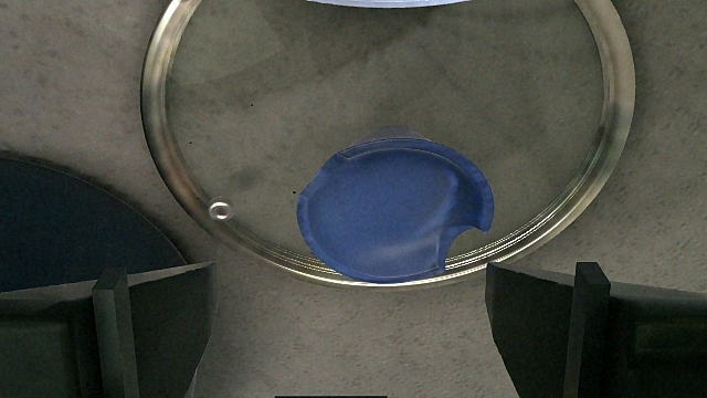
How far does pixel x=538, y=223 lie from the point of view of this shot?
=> About 33.4 centimetres
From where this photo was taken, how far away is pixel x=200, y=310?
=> About 18.3 centimetres
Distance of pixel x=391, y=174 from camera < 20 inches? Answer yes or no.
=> Yes
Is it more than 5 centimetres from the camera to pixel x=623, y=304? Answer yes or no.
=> Yes
